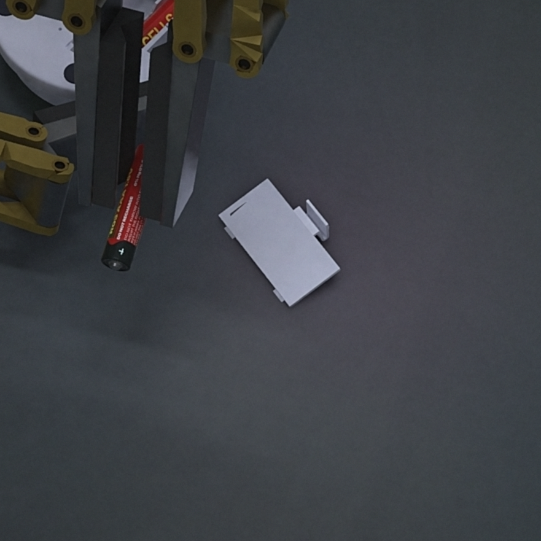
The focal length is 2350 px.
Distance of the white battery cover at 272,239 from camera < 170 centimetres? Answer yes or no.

yes

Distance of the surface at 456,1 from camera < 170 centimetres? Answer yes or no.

yes

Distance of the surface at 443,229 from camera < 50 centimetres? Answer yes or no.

no

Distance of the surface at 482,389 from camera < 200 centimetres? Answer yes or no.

yes

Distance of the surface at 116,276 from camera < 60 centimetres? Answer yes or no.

no

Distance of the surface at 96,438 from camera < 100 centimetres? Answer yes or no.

yes

